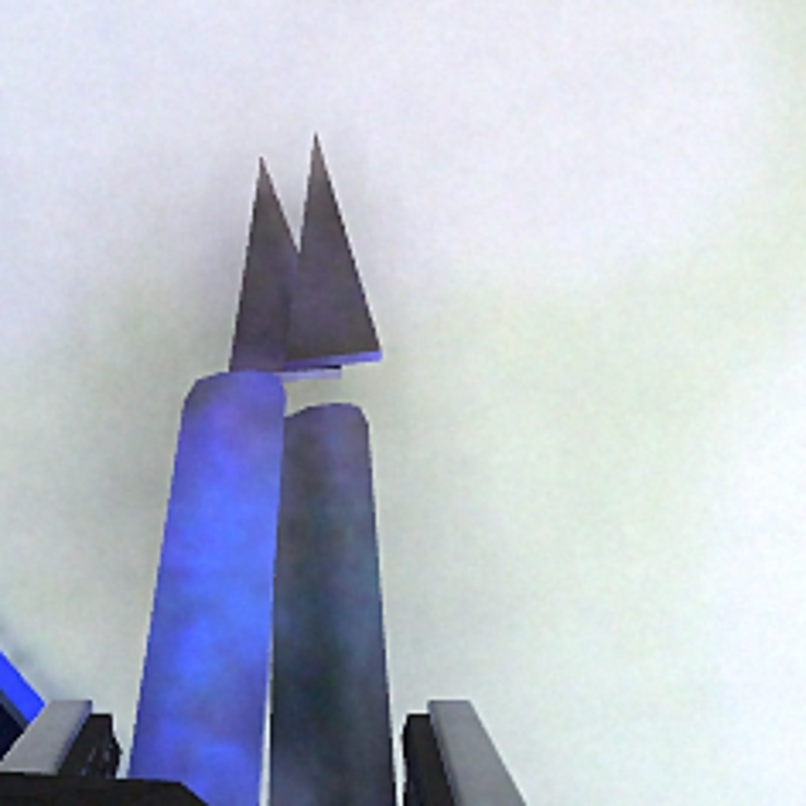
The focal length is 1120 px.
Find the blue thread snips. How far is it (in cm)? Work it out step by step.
Location: (312, 609)
Edges: (160, 559), (378, 549)
Apparent span = √((378 - 160)² + (559 - 549)²) = 218 px
Physical span ≈ 2.3 cm
Distance from the camera = focal length × physical span / apparent span = 1120 × 2.3 / 218 = 11.8 cm
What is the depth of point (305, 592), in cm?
11.3
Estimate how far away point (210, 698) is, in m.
0.106
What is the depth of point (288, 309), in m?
0.145
